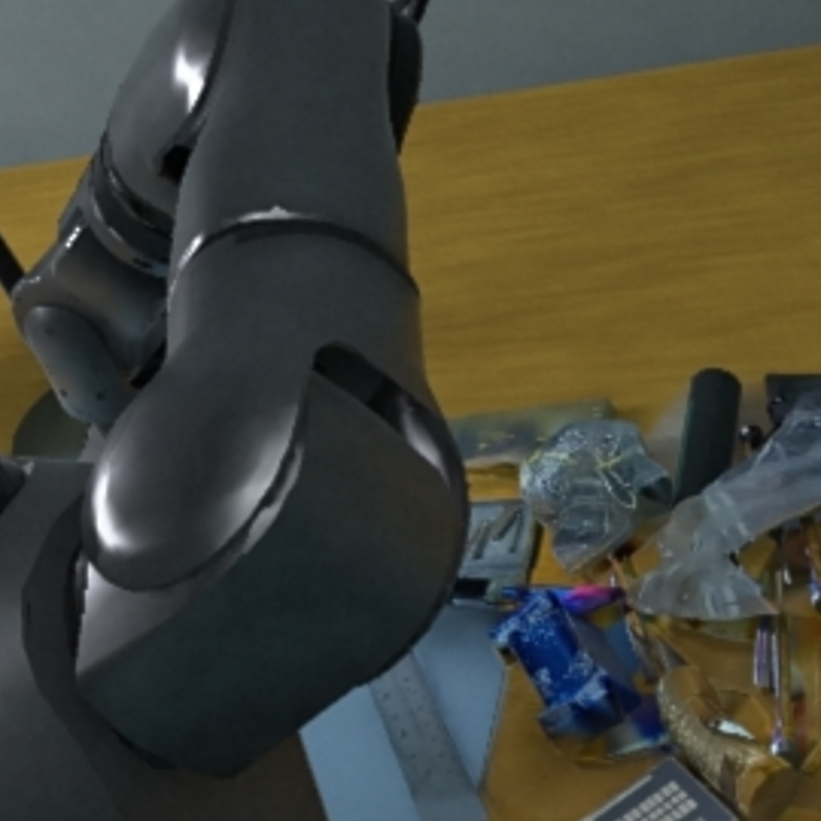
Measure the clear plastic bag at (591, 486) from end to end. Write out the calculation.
True size: about 6.5 cm
Edge pixels: (538, 522), (650, 447)
Size in the image = sqrt((650 - 538)^2 + (522 - 447)^2) = 135 px
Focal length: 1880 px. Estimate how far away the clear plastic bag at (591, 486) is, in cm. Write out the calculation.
Depth = focal length * true size / size in the image = 1880 * 6.5 / 135 = 90.5 cm
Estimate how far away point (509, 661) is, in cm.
82.6
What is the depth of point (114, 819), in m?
0.444
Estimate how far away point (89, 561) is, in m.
0.452
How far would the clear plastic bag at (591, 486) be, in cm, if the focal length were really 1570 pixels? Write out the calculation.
Depth = focal length * true size / size in the image = 1570 * 6.5 / 135 = 75.6 cm
